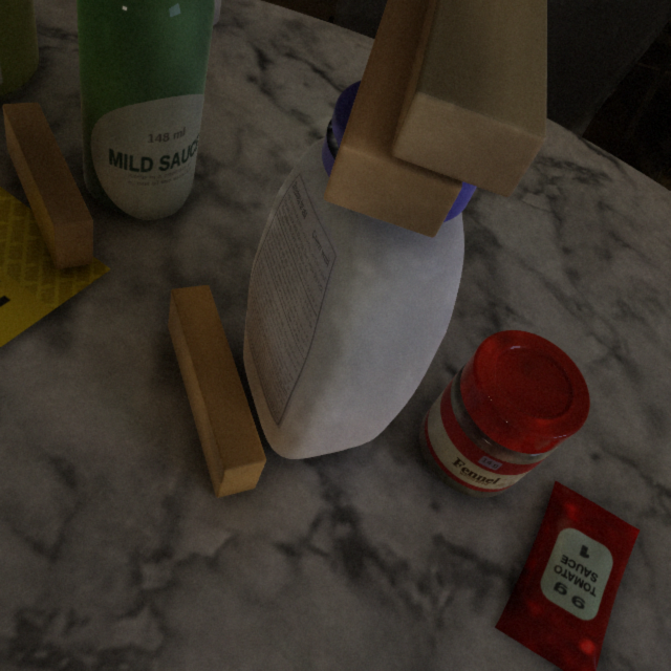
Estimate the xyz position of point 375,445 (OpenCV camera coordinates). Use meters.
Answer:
(0.016, 0.043, 0.258)

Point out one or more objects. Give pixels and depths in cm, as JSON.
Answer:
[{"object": "red sachet", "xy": [577, 542], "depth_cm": 24.9}, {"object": "green bottle", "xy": [160, 122], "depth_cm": 25.3}, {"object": "spice jar", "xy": [505, 402], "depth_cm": 21.7}, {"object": "light brown block", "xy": [445, 117], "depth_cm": 11.4}]

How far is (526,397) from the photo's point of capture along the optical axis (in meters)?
0.222

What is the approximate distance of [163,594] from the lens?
20.7 centimetres

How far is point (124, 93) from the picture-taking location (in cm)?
24.1

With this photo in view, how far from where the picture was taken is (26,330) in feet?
0.810

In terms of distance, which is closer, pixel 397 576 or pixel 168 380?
pixel 397 576

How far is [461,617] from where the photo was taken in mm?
227

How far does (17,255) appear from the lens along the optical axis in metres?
0.263

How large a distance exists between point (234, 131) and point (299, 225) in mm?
189

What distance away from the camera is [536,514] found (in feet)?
0.849

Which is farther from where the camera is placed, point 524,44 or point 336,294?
point 336,294

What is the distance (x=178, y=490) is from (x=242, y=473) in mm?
27

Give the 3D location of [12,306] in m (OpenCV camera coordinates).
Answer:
(-0.124, -0.011, 0.249)

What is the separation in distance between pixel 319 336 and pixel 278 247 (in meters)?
0.034

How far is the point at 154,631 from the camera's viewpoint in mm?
200

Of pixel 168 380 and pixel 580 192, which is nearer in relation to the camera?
pixel 168 380

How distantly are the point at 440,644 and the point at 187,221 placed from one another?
0.204 metres
